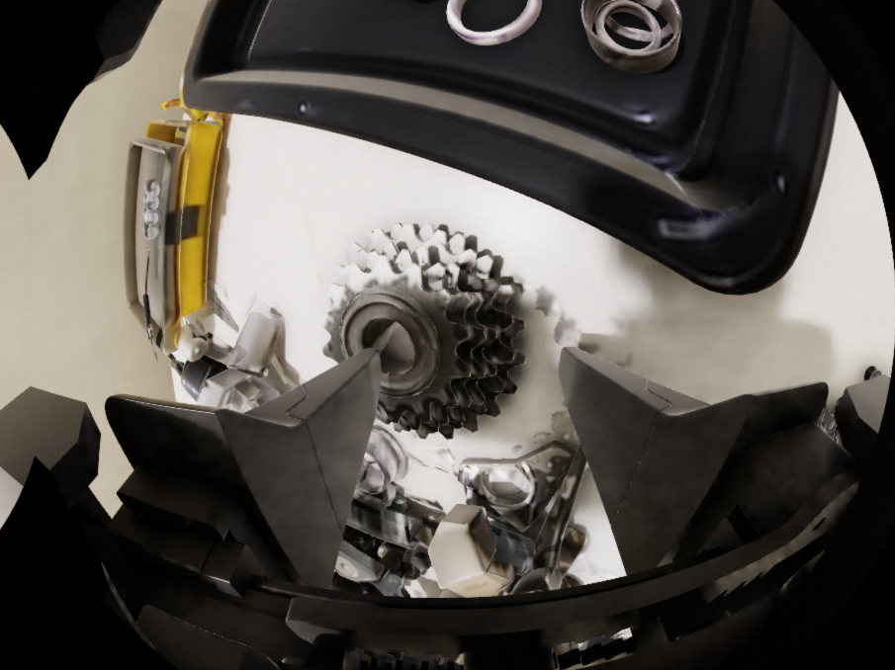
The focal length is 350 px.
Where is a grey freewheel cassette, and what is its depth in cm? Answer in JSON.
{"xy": [376, 298], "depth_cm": 12.0}
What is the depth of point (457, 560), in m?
0.119
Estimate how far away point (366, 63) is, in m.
0.126
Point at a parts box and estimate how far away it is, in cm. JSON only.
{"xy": [171, 247], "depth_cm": 17.3}
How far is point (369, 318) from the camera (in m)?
0.126
